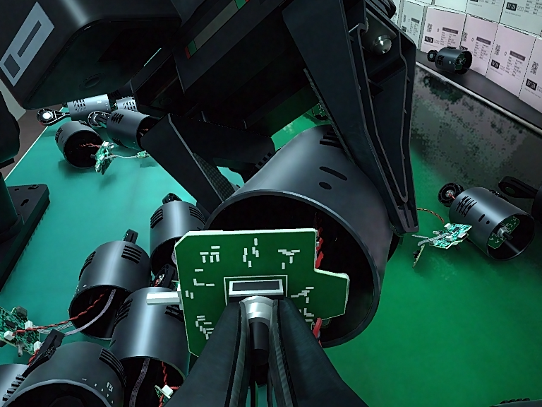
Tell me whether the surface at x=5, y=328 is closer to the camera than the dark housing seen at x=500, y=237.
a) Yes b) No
a) Yes
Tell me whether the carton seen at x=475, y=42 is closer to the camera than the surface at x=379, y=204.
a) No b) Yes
a) No
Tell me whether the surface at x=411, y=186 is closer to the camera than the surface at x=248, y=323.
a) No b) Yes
a) No
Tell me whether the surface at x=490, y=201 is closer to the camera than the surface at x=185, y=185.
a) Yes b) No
b) No
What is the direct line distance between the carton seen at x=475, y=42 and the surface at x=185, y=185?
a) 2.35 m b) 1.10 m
b) 1.10 m
